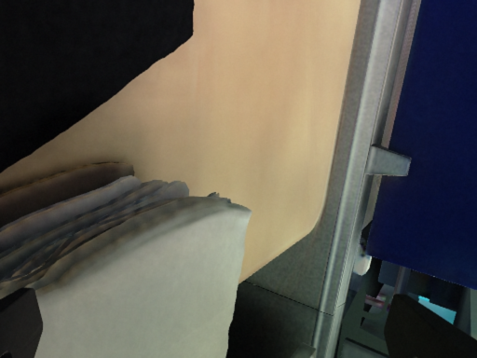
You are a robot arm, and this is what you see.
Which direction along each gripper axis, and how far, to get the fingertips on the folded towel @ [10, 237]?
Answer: 10.8 cm left, then 4.3 cm down, then 9.4 cm forward
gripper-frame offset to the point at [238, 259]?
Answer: 0.9 cm right, then 9.8 cm down, then 14.2 cm forward
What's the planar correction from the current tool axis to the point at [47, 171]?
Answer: 10.6 cm left, then 3.1 cm down
